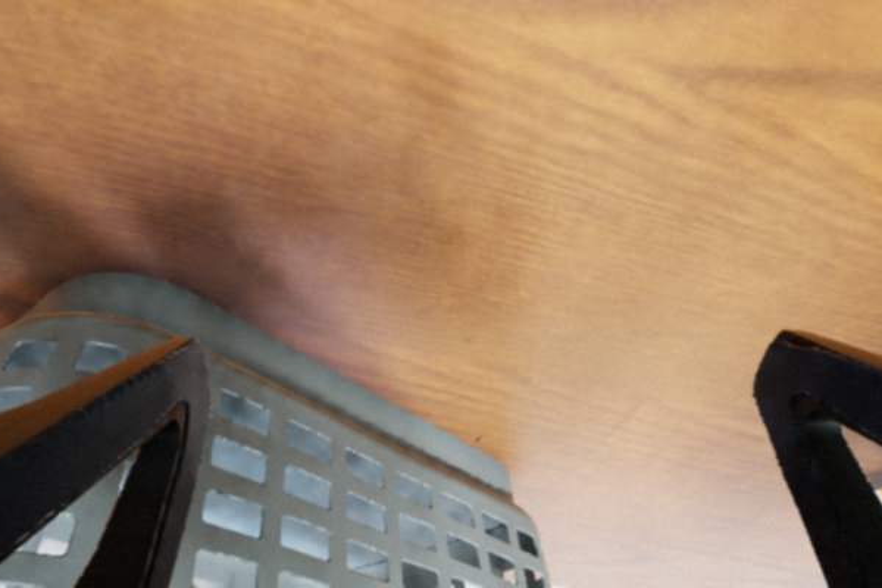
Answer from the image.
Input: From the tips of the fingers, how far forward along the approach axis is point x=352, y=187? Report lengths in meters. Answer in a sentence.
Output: The fingertips would draw level with point x=352, y=187 after a forward move of 0.148 m.
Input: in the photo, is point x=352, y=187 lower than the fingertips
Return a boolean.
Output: False.
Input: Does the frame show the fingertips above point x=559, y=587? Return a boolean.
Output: True.
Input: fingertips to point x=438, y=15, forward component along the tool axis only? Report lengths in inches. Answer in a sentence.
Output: Projected onto the approach axis, the distance from the fingertips to point x=438, y=15 comes to 5.0 in.
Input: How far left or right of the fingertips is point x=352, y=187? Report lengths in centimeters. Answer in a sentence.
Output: The lateral move that lines the hand up with point x=352, y=187 is 3.8 cm left.
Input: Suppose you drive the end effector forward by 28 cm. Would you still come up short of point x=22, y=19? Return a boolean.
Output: false
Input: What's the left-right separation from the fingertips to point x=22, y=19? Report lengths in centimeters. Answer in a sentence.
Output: Taken left-right from the claw, point x=22, y=19 is located 13.2 cm left.
